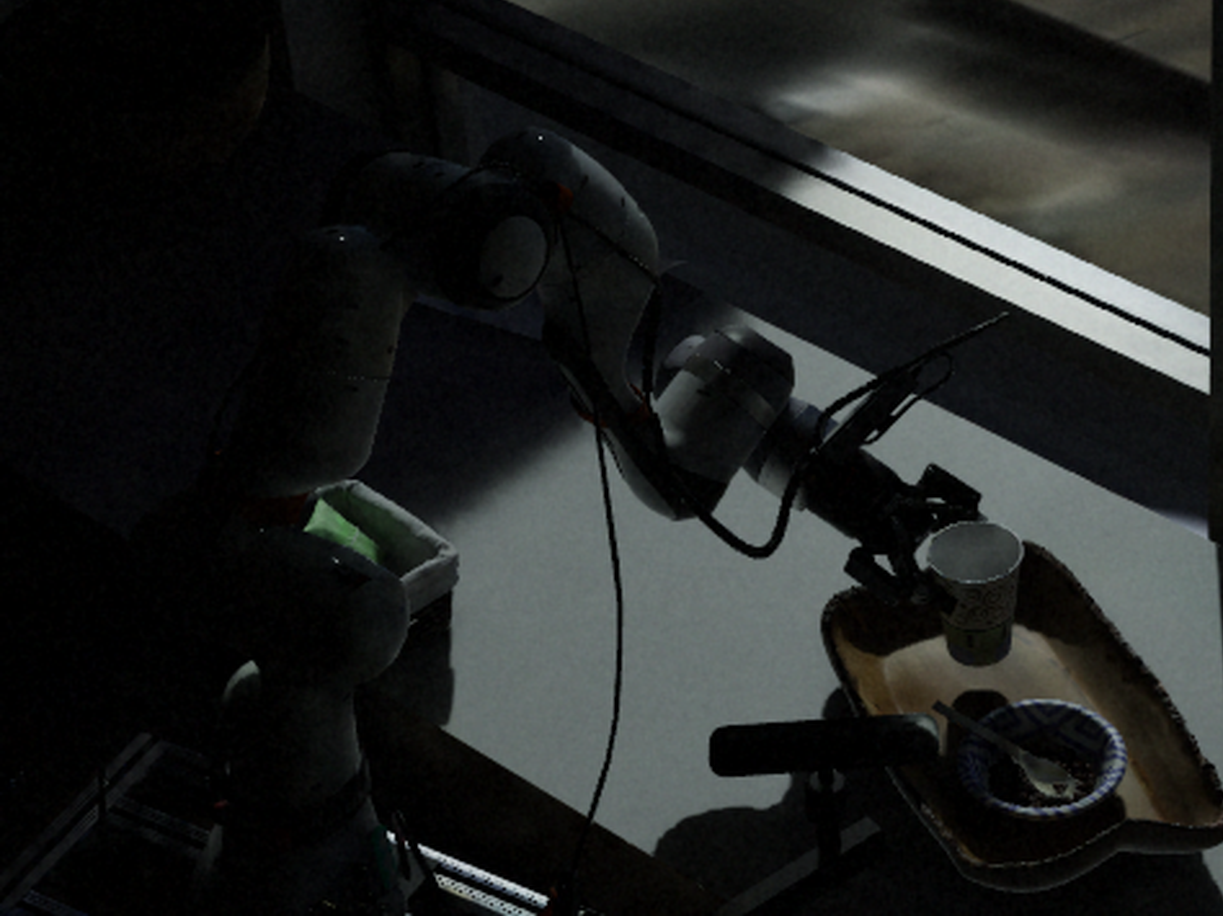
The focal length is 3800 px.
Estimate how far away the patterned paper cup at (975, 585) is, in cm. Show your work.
True size ~ 13.3 cm
Opposite edges: (975, 521), (975, 667)
Size in pixels = 667 - 521 = 146 px
Depth = focal length * true size / size in pixels = 3800 * 13.3 / 146 = 346.2 cm
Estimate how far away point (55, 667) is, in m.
4.823
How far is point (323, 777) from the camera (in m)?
3.175
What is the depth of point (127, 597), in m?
3.836
